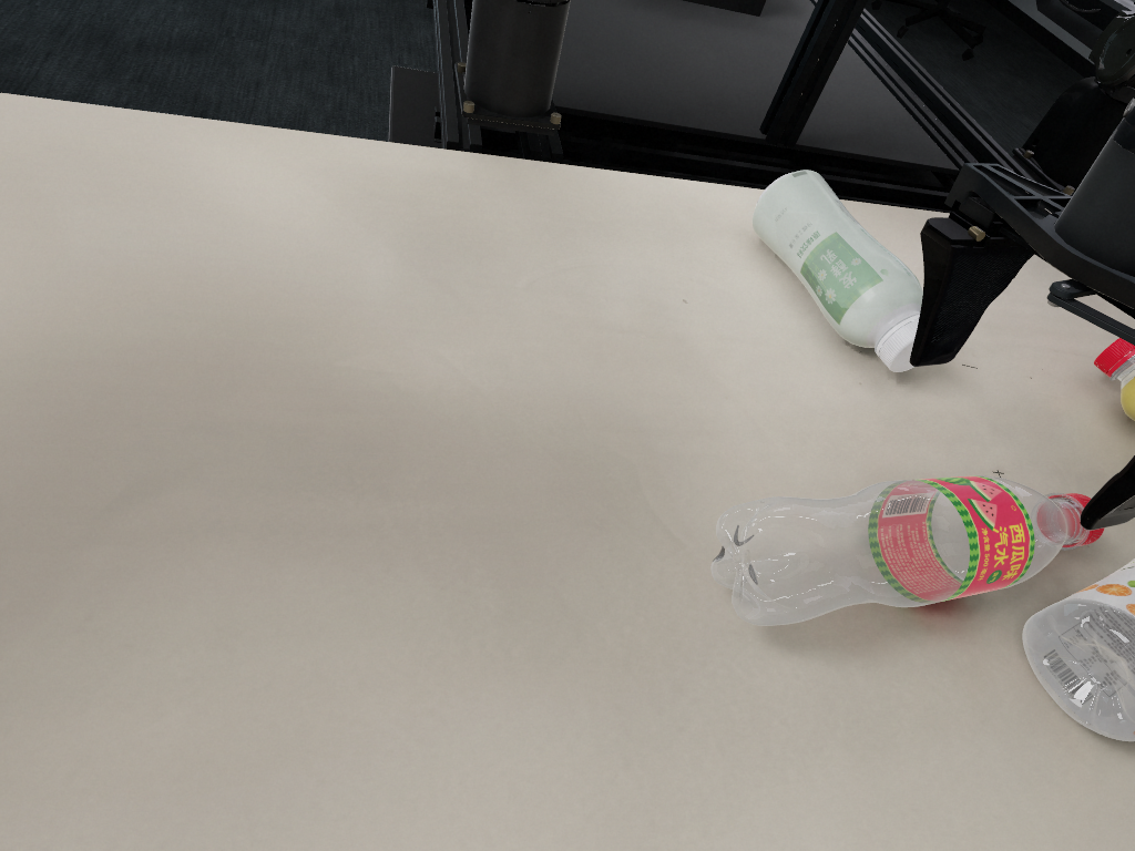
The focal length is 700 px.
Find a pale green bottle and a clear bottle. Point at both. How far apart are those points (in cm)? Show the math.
Pale green bottle: pixel (830, 248), depth: about 49.7 cm
Clear bottle: pixel (793, 545), depth: about 30.6 cm
Offset across the image: about 19.8 cm
Depth offset = 49.7 - 30.6 = 19.1 cm
Total distance = sqrt(offset across the image^2 + depth offset^2) = sqrt(19.8^2 + 19.1^2) = 27.5 cm
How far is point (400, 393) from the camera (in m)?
0.387
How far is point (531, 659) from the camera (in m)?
0.308
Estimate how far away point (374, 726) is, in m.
0.276
